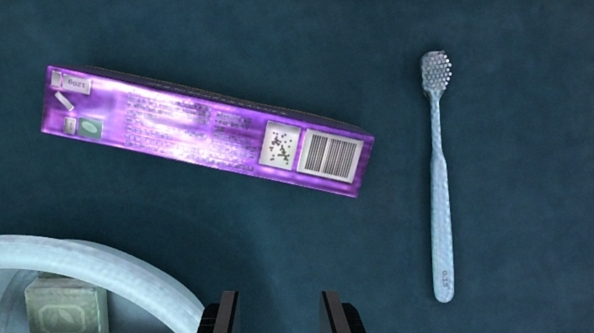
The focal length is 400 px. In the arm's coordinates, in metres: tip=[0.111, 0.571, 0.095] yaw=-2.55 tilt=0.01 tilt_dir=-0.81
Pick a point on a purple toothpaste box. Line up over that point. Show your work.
Purple toothpaste box: pixel (173, 123)
Where the gripper would land: (276, 214)
Offset right in the image: about -0.059 m
Offset up in the image: about 0.072 m
Image right, in the arm's axes = (cos(yaw), sin(yaw)) = (cos(-2.55), sin(-2.55)) = (-0.830, -0.558)
Image up, in the arm's axes = (-sin(yaw), cos(yaw)) = (0.558, -0.830)
Move = offset right * image right + offset up * image up = -0.059 * (-0.830, -0.558) + 0.072 * (0.558, -0.830) = (0.089, -0.027) m
Target = tip + move = (0.111, 0.571) + (0.089, -0.027) = (0.200, 0.544) m
Distance to move = sqrt(0.089^2 + (-0.027)^2) = 0.093 m
Lined up already (within 0.02 m)? 0.093 >= 0.02, so no
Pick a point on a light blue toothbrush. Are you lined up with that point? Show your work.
Light blue toothbrush: pixel (430, 75)
Where the gripper would land: (276, 214)
Offset right in the image: about 0.099 m
Offset up in the image: about 0.097 m
Image right, in the arm's axes = (cos(yaw), sin(yaw)) = (cos(-2.55), sin(-2.55)) = (-0.830, -0.558)
Image up, in the arm's axes = (-sin(yaw), cos(yaw)) = (0.558, -0.830)
Move = offset right * image right + offset up * image up = 0.099 * (-0.830, -0.558) + 0.097 * (0.558, -0.830) = (-0.028, -0.136) m
Target = tip + move = (0.111, 0.571) + (-0.028, -0.136) = (0.083, 0.435) m
Distance to move = sqrt((-0.028)^2 + (-0.136)^2) = 0.139 m
Lined up (within 0.02 m)? 0.139 >= 0.02, so no
